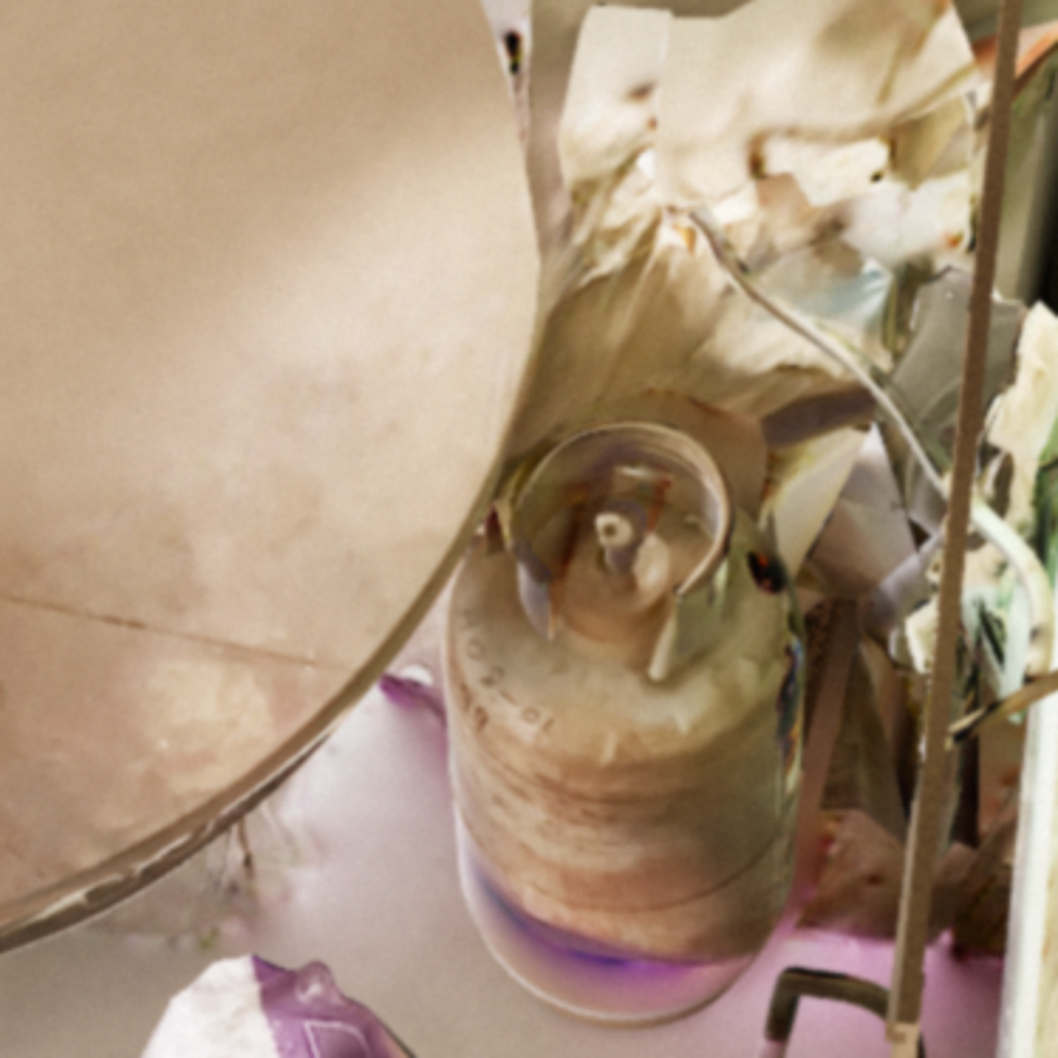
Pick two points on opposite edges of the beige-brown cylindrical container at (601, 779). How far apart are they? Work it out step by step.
Real size ≈ 30.7 cm
Edges: (447, 722), (803, 722)
Apparent size = 803 − 447 = 356 px
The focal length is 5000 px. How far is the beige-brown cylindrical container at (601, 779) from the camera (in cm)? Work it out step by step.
Distance from the camera = focal length × real size ÷ apparent size = 5000 × 30.7 ÷ 356 = 431.2 cm
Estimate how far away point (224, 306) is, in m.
4.174
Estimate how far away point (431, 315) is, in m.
4.161
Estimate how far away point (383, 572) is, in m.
4.045
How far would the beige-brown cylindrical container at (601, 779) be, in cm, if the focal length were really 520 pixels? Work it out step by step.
Distance from the camera = focal length × real size ÷ apparent size = 520 × 30.7 ÷ 356 = 44.8 cm
